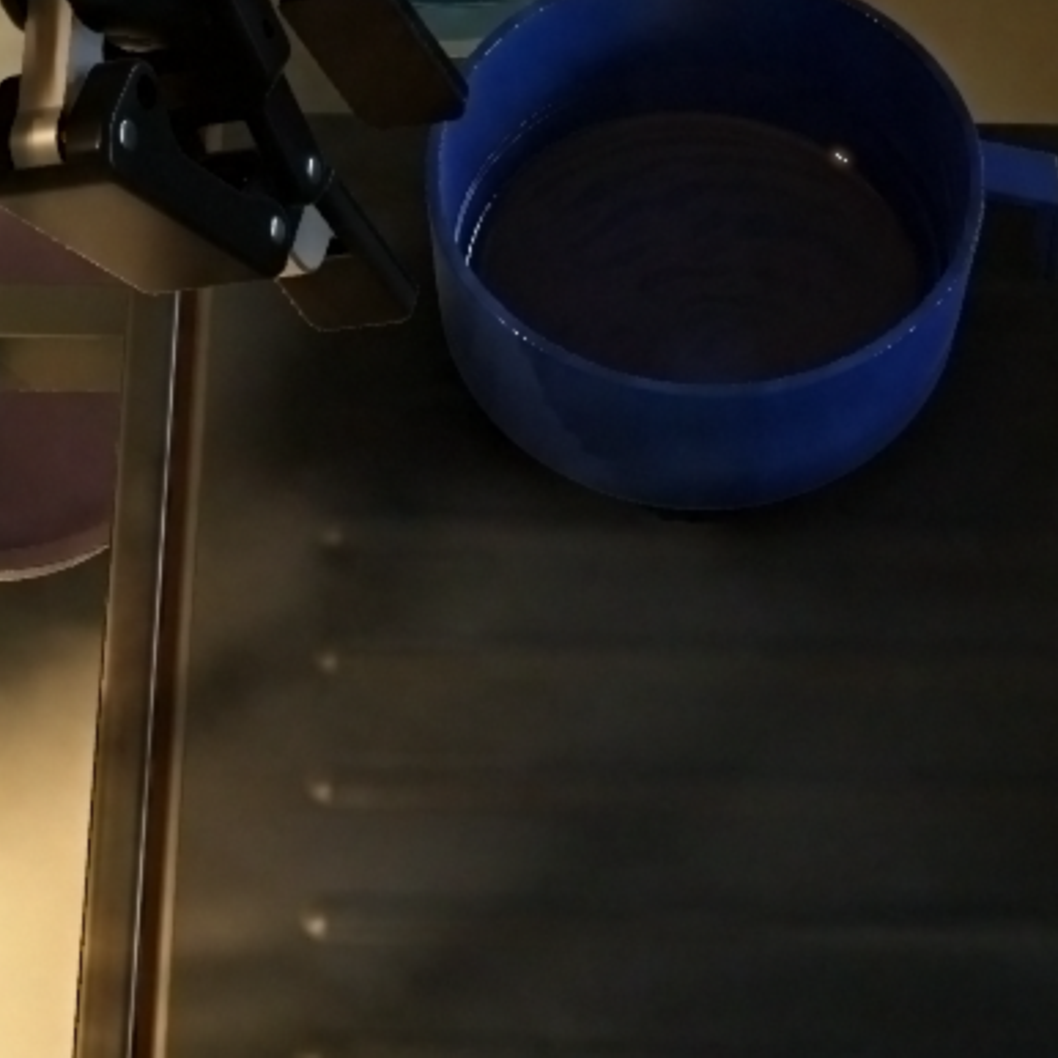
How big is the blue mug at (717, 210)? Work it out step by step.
Real size ~ 11.3 cm
Edge pixels: (499, 425), (903, 27)
Size in pixels = sqrt((903 - 499)**2 + (425 - 27)**2) = 567 px
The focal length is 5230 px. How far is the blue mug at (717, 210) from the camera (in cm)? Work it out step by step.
Distance from the camera = focal length * real size / size in pixels = 5230 * 11.3 / 567 = 104.2 cm
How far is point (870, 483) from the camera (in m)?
1.018
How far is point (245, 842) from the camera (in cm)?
97.0
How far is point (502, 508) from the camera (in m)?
1.015
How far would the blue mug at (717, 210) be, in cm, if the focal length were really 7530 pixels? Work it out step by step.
Distance from the camera = focal length * real size / size in pixels = 7530 * 11.3 / 567 = 150.1 cm
